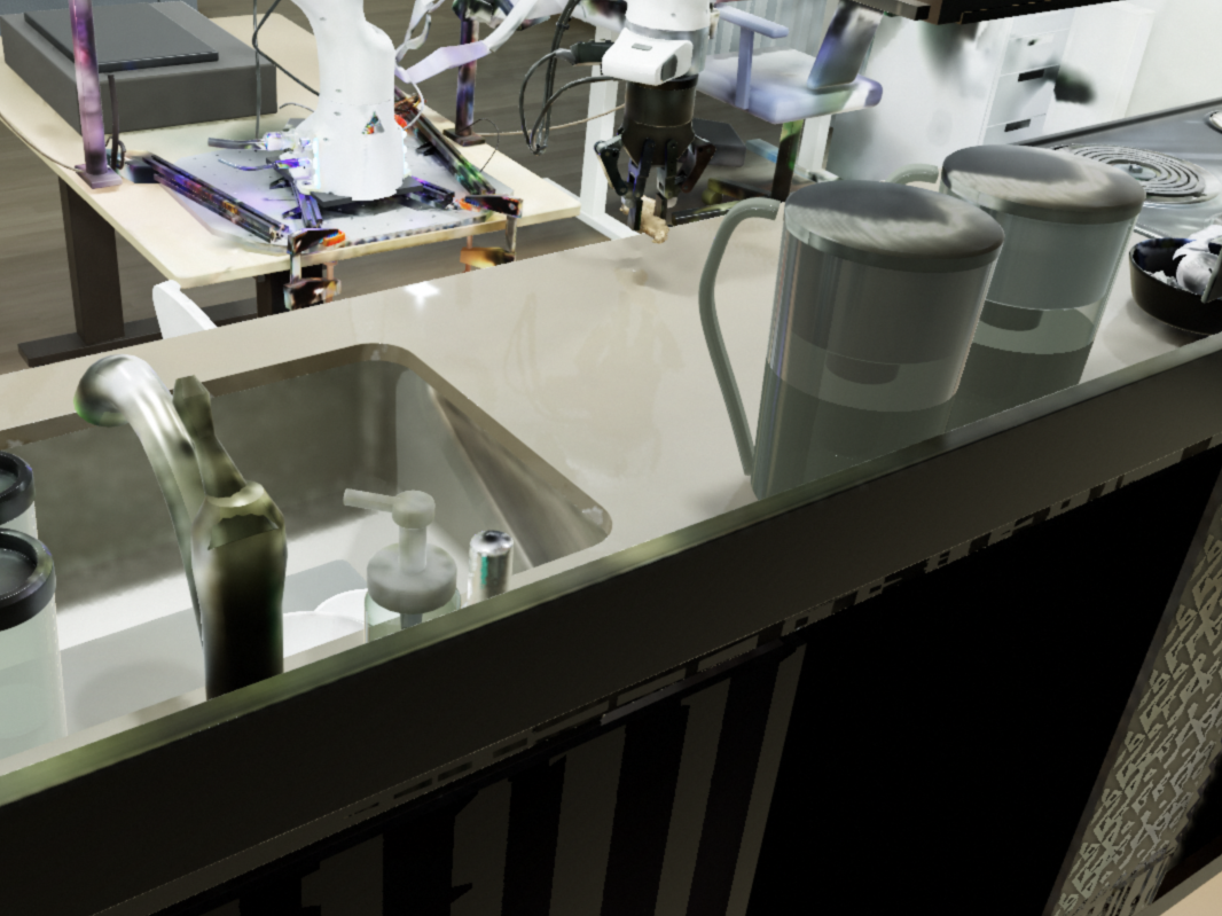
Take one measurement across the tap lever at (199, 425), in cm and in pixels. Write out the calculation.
Actual size ≈ 7.8 cm
Edge pixels: (180, 378), (229, 497)
Size in pixels = √((229 - 180)² + (497 - 378)²) = 129 px
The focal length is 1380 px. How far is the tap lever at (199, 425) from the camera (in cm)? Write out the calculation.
Depth = focal length × actual size / size in pixels = 1380 × 7.8 / 129 = 83.4 cm
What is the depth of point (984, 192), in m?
1.114
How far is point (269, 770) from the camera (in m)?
0.794
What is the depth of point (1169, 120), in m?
2.188
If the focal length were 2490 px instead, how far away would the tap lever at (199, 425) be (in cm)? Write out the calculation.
Depth = focal length × actual size / size in pixels = 2490 × 7.8 / 129 = 150.6 cm
